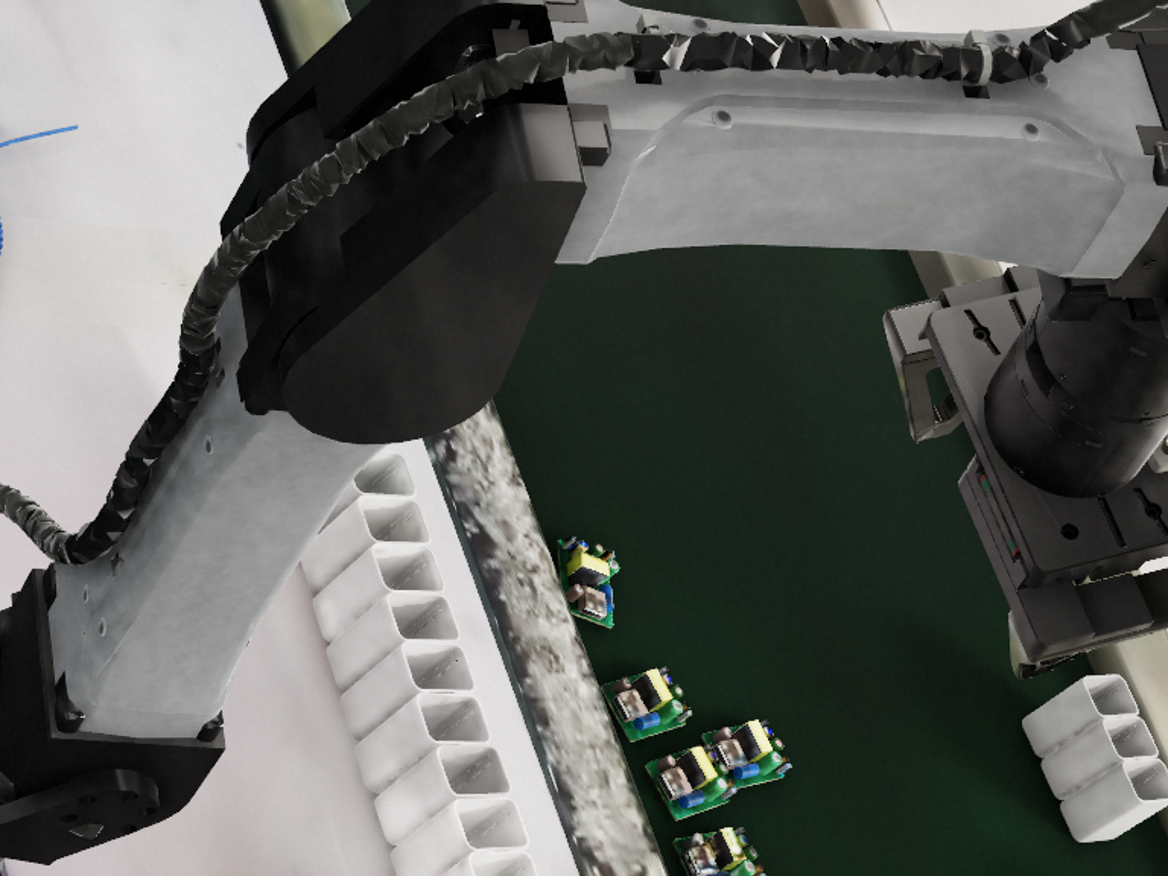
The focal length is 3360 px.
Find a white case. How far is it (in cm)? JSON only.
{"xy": [467, 780], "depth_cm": 146.0}
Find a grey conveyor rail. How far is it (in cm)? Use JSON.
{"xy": [572, 771], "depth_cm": 154.2}
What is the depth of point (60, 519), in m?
1.437
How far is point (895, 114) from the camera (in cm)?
92.1
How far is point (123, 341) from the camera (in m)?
1.519
